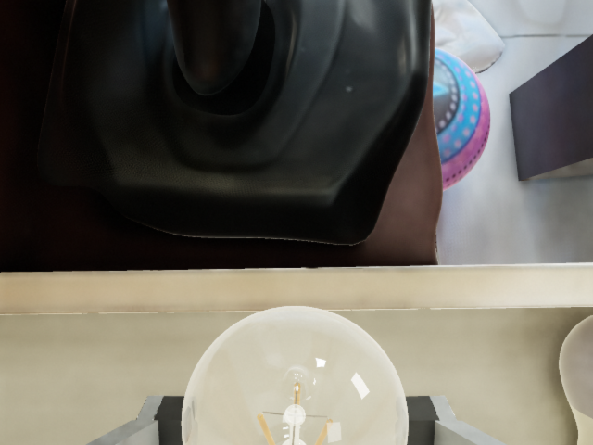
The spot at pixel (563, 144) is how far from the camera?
83.2 cm
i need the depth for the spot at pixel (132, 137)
45.6 cm
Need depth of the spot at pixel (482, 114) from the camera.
81.6 cm
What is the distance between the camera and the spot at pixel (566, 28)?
101.5 cm
